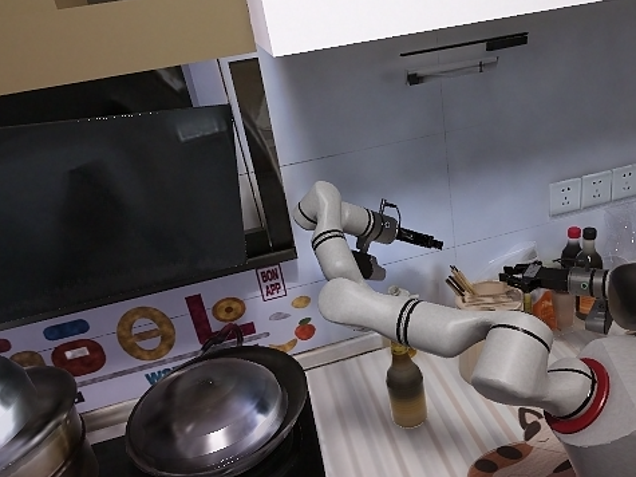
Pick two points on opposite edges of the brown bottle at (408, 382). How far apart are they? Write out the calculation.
True size ~ 7.5 cm
Opposite edges: (387, 386), (422, 380)
Apparent size = sqrt((422 - 387)**2 + (386 - 380)**2) = 36 px
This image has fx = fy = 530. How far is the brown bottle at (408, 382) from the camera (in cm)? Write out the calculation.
Depth = focal length * true size / apparent size = 530 * 7.5 / 36 = 110.4 cm
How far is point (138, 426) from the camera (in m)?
0.995
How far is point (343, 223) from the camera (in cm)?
96.0
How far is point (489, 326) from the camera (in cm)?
70.7
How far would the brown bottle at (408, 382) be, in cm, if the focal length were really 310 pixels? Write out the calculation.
Depth = focal length * true size / apparent size = 310 * 7.5 / 36 = 64.6 cm
